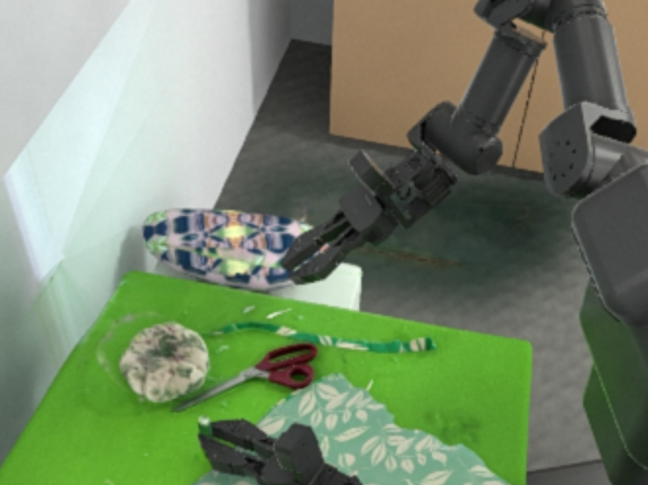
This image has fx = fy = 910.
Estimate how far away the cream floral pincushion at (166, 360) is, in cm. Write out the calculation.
Physical size ≈ 12.5 cm
Endpoints: (122, 374), (205, 349)
Apparent size = √((205 - 122)² + (374 - 349)²) = 87 px
Depth = focal length · physical size / apparent size = 910 · 12.5 / 87 = 130.7 cm
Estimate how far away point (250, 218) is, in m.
2.01
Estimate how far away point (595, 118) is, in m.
1.13
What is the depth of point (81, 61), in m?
1.64
